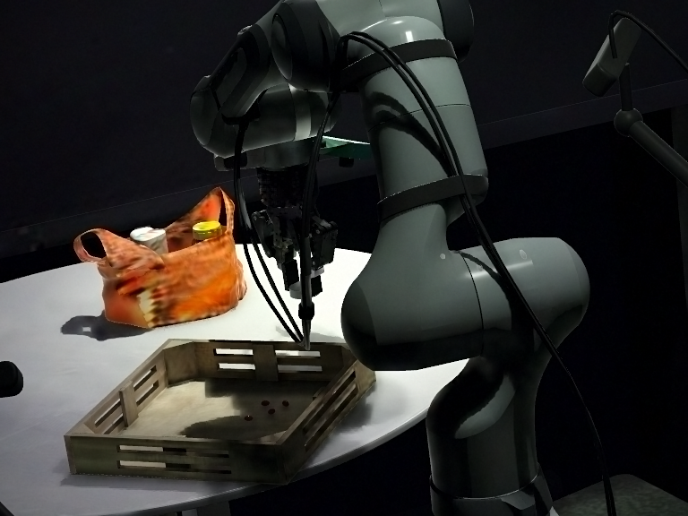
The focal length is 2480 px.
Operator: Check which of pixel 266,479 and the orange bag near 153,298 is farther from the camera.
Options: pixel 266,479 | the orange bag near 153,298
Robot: the orange bag near 153,298
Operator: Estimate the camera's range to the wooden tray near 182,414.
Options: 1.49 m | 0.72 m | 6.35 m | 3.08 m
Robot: 3.08 m
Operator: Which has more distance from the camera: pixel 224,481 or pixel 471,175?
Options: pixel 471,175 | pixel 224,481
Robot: pixel 224,481
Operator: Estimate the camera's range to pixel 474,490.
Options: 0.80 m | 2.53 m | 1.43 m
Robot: 2.53 m
